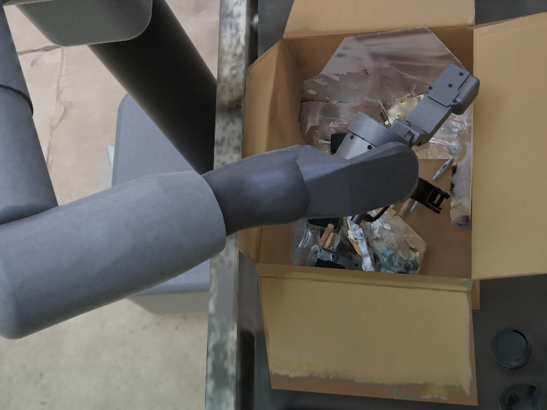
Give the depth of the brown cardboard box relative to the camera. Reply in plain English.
The camera is separated from the brown cardboard box by 966 mm.
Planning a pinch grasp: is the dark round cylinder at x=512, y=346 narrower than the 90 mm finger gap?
Yep.
